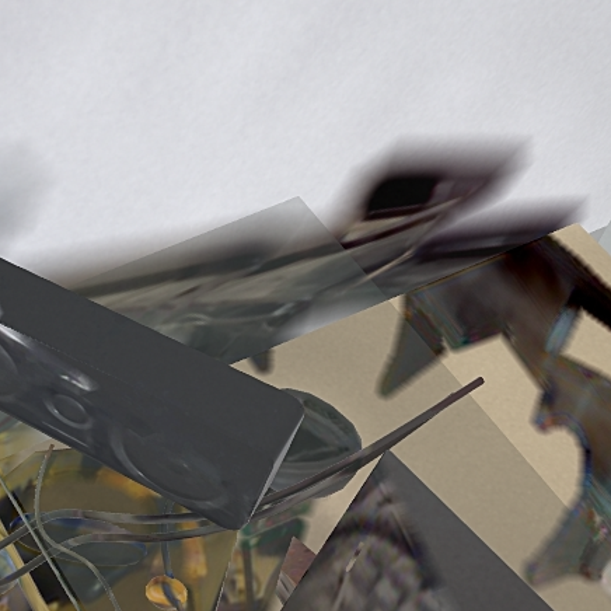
Tell me if the black speaker at (x=18, y=363) is nearer to the camera than 50 cm. Reply YES or NO.
NO
Tell me if the surface at (x=492, y=558) is nearer to the camera than 30 cm. Reply YES or NO.
NO
Tell me if the surface at (x=380, y=465) is nearer to the camera than 50 cm. Reply YES or NO.
NO
Tell me if the surface at (x=35, y=419) is nearer to the camera than 30 cm. Reply YES or NO.
NO
